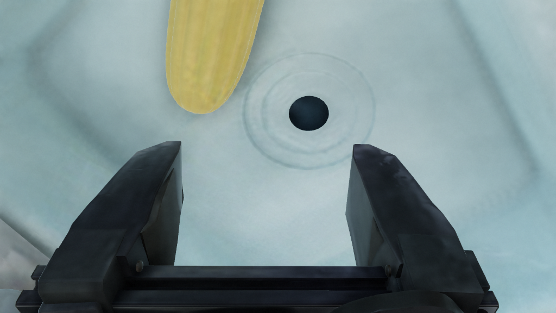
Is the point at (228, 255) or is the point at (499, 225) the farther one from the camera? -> the point at (228, 255)
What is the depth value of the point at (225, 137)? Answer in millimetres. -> 187 millimeters
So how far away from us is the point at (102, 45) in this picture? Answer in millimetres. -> 168 millimeters
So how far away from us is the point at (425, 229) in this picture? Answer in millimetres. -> 87 millimeters
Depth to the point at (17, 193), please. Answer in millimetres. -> 154 millimeters
